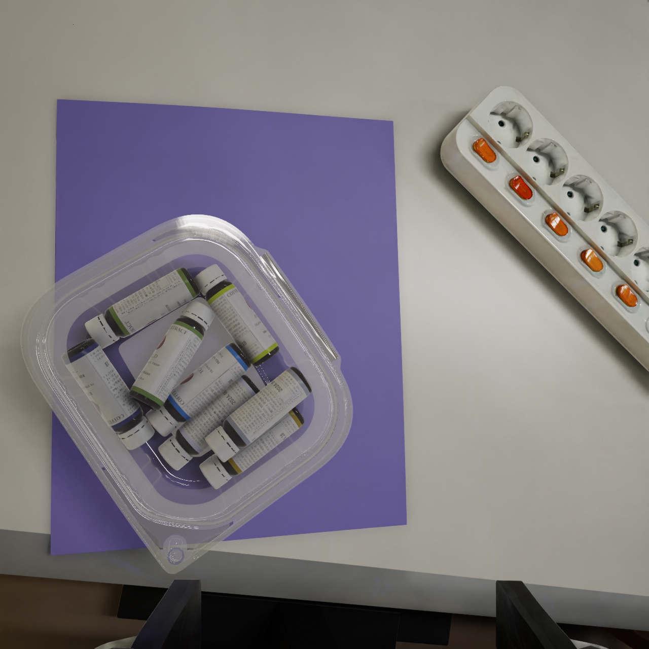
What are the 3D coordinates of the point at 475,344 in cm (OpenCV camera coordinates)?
(12.7, 1.7, 44.6)

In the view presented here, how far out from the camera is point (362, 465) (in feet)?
1.36

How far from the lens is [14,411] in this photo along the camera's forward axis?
37.1 cm

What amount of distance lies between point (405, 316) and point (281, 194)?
14.0cm

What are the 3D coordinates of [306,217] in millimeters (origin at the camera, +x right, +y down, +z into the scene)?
(-14, -85, 424)

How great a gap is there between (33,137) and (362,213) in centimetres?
25.3

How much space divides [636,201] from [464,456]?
0.29 metres

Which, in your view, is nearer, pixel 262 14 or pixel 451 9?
pixel 262 14

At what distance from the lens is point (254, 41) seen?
431mm

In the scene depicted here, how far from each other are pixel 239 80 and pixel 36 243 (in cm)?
20.0

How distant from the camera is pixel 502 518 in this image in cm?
43.7

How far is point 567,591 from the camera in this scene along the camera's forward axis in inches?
17.51

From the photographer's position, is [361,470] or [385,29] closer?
[361,470]

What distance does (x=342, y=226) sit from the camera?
1.409 ft

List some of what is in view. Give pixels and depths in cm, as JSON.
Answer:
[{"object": "clear plastic container", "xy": [237, 375], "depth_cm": 33.6}, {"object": "white power strip", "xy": [562, 195], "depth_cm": 45.1}]

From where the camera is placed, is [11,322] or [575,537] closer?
[11,322]

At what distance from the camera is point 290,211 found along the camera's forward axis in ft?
1.38

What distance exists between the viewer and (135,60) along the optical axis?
410 millimetres
